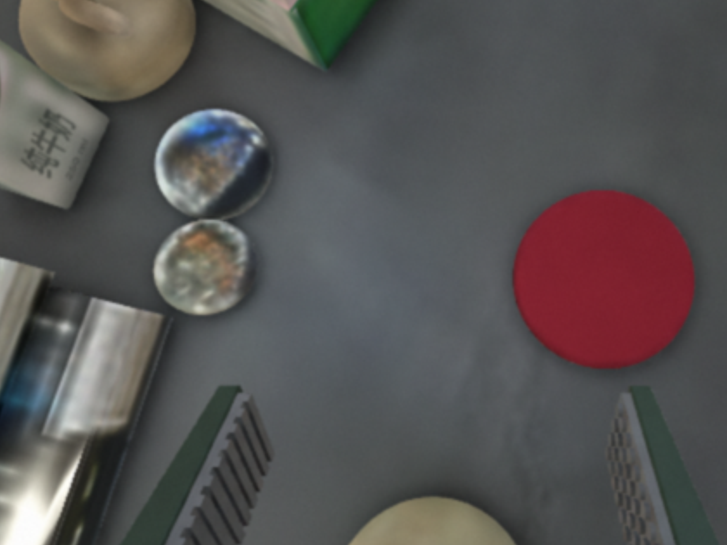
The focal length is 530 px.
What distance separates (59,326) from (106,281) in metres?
0.038

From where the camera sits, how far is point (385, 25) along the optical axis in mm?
302

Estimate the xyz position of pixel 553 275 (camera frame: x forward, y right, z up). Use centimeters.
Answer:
(24.7, 9.3, -0.2)

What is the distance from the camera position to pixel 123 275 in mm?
304

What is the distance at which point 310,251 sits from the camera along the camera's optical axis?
0.283 metres

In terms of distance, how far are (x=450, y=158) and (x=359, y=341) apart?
10.4 cm

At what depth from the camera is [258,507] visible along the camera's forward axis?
0.856ft

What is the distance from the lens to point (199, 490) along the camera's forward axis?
10.6 centimetres

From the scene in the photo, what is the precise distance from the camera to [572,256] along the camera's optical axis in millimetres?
247

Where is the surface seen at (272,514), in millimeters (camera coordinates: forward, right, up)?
(259, -39, -115)

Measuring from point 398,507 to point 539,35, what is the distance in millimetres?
247

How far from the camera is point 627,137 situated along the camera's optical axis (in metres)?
0.257

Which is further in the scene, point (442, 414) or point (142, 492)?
point (142, 492)

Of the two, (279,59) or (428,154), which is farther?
(279,59)

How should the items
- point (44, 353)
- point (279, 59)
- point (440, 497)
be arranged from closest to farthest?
point (440, 497) → point (44, 353) → point (279, 59)

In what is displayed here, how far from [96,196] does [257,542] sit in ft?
0.635

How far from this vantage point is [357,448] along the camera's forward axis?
0.839ft
